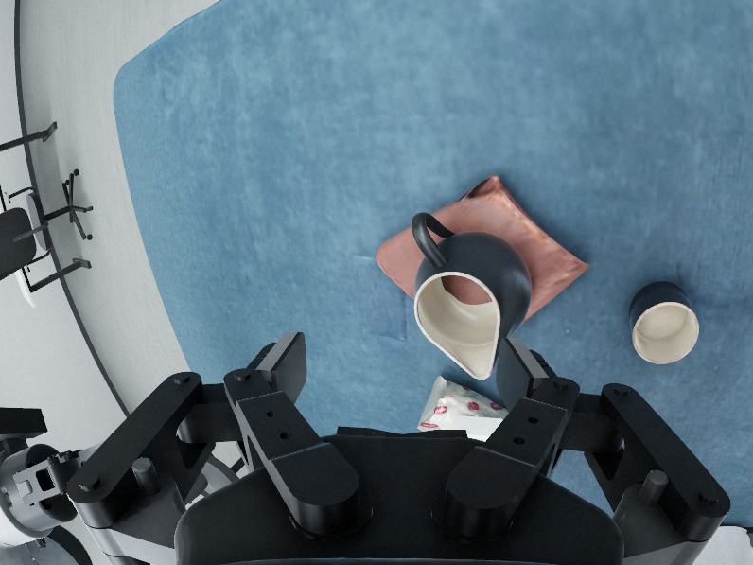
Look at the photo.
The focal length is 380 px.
How far forward, along the gripper's axis, is the small black cup at (662, 337) from the tips of the jaws? (in cm)
Answer:
Roughly 11.6 centimeters ahead of the tips.
How far forward, along the gripper's axis, is the black pitcher at (454, 255) from the tips of the jaws? (in cm)
Answer:
Roughly 11.2 centimeters ahead of the tips.
How far forward, along the gripper's axis, is the surface at (207, 68) from the tips of the jaws? (in cm)
Answer:
Roughly 27.9 centimeters ahead of the tips.
Which vertical way does the arm shift, in its camera's picture, to aim straight at the black pitcher at (454, 255)?
Answer:
Move the hand up.
